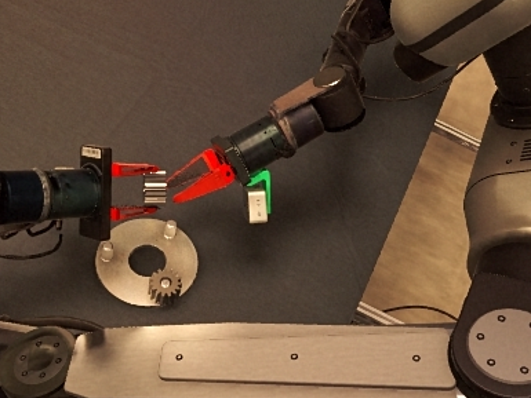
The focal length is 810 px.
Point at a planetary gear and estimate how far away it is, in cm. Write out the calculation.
Location: (153, 181)
Edge pixels: (154, 172), (154, 206)
Size in the image = 206 - 172 = 34 px
Physical size ≈ 4.1 cm
Distance from the camera = focal length · physical size / size in the image = 810 · 4.1 / 34 = 97.7 cm
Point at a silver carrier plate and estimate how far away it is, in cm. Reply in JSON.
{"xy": [117, 269], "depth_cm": 108.0}
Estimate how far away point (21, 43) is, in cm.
133.2
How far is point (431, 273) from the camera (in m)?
2.266
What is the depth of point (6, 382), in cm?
61.6
